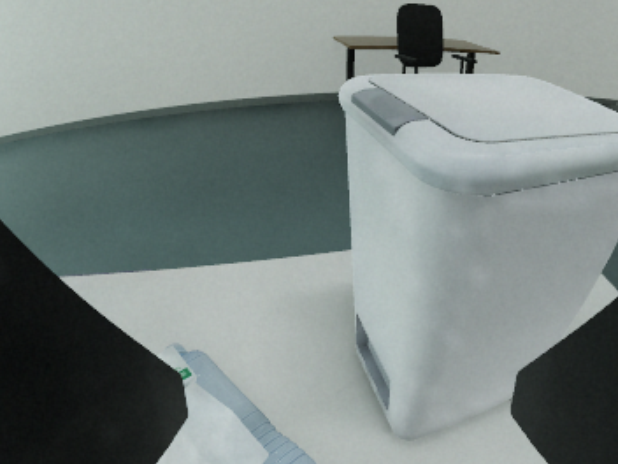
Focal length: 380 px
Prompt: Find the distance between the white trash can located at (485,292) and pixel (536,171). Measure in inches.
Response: About 3.6 inches

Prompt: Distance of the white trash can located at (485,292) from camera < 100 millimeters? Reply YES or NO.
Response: NO

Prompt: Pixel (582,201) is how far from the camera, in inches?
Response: About 8.3 inches

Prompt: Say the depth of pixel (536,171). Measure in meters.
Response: About 0.180 meters

